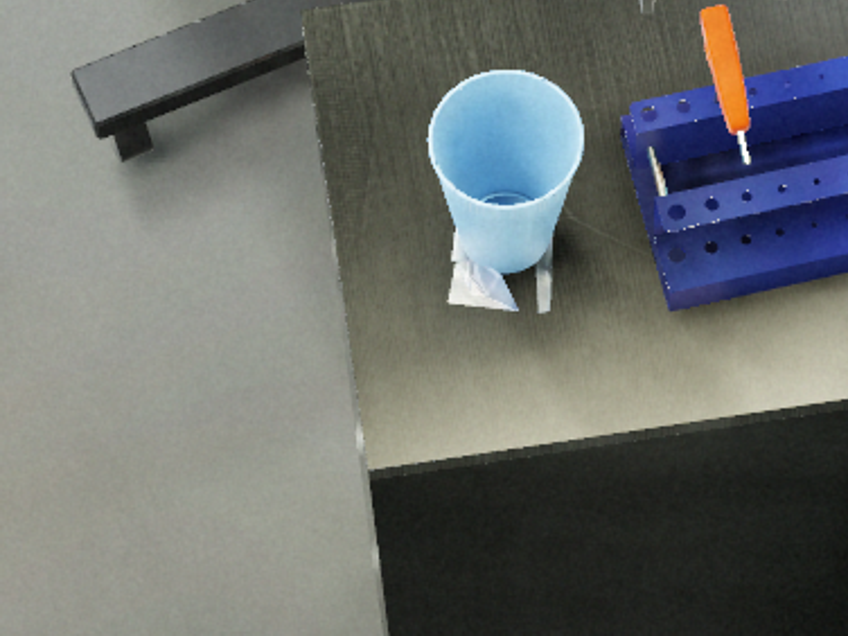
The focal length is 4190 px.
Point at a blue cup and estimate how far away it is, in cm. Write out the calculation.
Pixel: (495, 197)
Edges: (428, 140), (566, 192)
Apparent size = √((566 - 428)² + (192 - 140)²) = 147 px
Physical size ≈ 8.6 cm
Depth = focal length · physical size / apparent size = 4190 · 8.6 / 147 = 245.1 cm
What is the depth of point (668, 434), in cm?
252.1
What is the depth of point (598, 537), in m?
2.66
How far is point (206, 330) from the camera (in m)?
3.58
